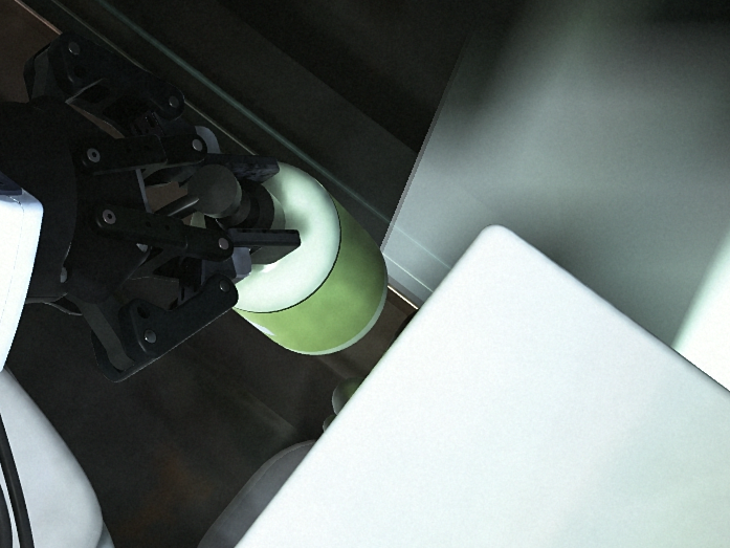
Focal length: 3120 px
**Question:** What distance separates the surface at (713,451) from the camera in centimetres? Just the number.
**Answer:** 126

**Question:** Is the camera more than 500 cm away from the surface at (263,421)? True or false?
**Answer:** False.

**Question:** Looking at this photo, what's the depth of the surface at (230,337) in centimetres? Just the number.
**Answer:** 200

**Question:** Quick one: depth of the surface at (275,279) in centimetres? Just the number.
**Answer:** 125

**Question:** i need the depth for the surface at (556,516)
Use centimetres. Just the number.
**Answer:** 124

